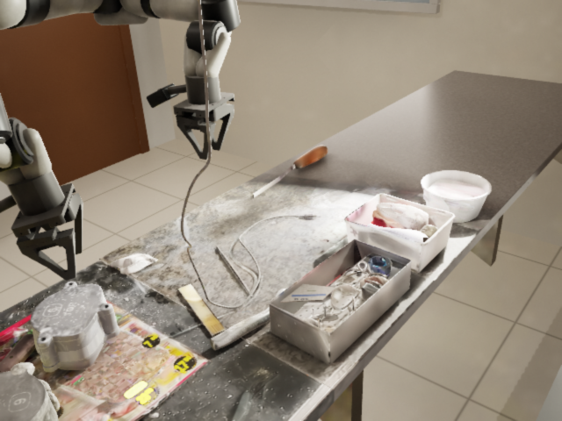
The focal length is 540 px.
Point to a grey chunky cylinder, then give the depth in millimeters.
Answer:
(61, 318), 697 millimeters

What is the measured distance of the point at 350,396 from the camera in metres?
0.765

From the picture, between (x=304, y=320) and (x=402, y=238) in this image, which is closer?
(x=304, y=320)

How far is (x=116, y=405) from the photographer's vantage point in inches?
25.38

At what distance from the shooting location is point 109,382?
678 millimetres

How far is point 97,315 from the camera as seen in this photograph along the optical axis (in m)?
0.708

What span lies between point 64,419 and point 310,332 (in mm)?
307

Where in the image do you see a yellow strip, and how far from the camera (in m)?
(210, 324), 0.767 m

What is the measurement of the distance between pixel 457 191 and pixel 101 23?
762mm

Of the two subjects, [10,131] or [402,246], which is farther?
[402,246]

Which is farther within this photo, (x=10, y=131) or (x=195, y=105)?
(x=195, y=105)

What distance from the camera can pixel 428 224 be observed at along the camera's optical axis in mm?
940

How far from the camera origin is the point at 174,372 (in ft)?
2.263

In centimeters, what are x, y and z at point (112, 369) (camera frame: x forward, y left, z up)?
(69.9, 21.6, -20.4)

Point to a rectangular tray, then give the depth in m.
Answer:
[329,349], 0.681 m

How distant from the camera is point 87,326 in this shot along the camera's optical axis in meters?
0.682

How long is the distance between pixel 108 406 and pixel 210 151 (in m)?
0.329

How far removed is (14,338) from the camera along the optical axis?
29.96 inches

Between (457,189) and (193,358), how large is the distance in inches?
23.21

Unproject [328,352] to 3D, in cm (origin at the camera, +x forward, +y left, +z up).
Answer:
(68.4, -6.0, -17.8)
